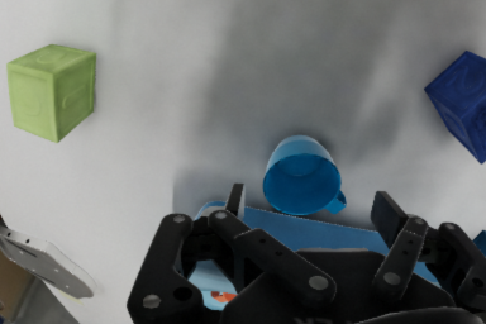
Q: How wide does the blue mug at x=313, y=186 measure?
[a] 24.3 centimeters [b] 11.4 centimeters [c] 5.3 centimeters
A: [c] 5.3 centimeters
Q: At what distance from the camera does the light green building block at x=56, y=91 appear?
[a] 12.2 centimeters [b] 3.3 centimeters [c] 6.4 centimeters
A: [a] 12.2 centimeters
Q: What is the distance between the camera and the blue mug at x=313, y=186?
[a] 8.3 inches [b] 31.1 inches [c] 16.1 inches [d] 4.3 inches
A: [a] 8.3 inches
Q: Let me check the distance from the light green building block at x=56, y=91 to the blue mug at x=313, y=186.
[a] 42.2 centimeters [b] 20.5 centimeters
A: [b] 20.5 centimeters
